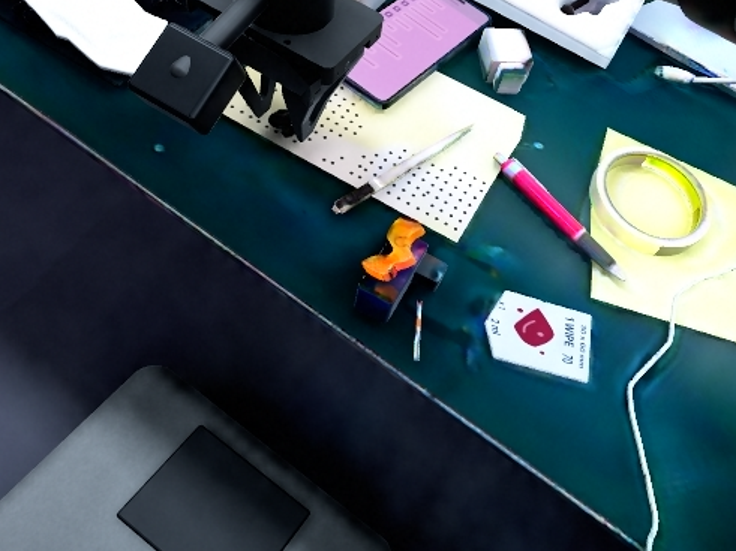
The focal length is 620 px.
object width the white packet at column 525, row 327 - 7 cm
